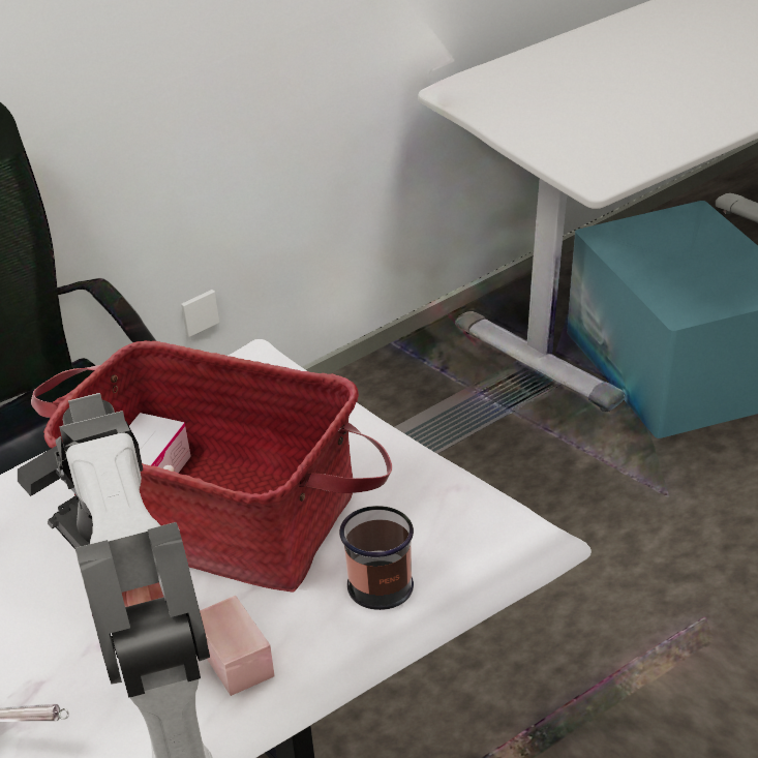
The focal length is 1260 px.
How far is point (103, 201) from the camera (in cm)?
258.8
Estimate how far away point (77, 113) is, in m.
2.451
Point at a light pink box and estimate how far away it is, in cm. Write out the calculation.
Location: (248, 668)
Edge pixels: (216, 603), (253, 685)
Span in the image = √((253 - 216)² + (685 - 603)²) = 90 px
Physical span ≈ 11.3 cm
Distance from the camera = focal length · physical span / span in the image = 1260 · 11.3 / 90 = 158.2 cm
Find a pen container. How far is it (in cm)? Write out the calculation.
Location: (382, 563)
Edge pixels: (376, 505), (376, 610)
Span in the image = 610 - 505 = 105 px
Physical span ≈ 13.2 cm
Distance from the camera = focal length · physical span / span in the image = 1260 · 13.2 / 105 = 158.4 cm
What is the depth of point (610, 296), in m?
2.903
